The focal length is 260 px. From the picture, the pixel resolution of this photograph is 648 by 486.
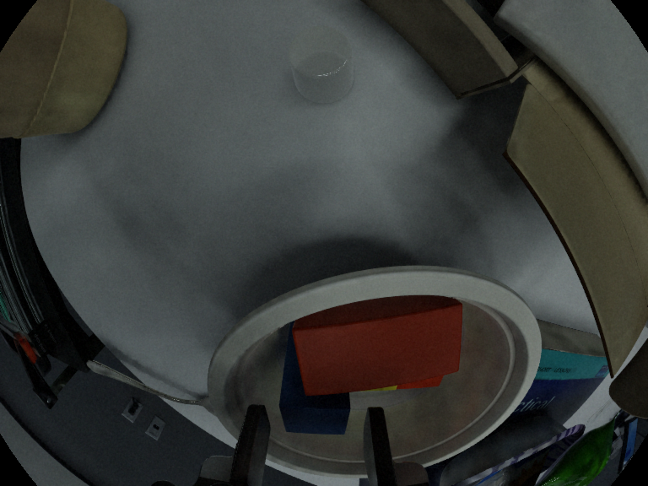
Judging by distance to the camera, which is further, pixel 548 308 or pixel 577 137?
pixel 548 308

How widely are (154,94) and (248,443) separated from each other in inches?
6.64

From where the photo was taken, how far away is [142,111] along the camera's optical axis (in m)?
0.106

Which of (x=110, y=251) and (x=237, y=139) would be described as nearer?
(x=237, y=139)

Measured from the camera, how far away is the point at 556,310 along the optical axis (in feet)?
0.460

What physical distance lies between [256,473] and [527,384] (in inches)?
4.92

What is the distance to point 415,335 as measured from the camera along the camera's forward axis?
0.262ft

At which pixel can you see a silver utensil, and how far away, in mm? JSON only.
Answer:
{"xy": [205, 402], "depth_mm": 179}

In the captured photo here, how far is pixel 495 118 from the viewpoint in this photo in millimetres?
101

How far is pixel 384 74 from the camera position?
9.9cm

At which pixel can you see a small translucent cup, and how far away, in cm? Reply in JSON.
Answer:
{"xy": [330, 77], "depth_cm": 7.4}

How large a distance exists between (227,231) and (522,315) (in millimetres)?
137

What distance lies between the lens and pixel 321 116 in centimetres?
10.8

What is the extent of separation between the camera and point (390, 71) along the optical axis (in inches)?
3.87

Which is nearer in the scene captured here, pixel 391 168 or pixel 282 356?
pixel 391 168

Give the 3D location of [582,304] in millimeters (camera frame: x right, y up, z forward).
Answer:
(223, -53, 139)

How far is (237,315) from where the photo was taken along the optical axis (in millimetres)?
147

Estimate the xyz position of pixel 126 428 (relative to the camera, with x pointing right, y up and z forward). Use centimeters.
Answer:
(-89.1, -83.8, 71.1)
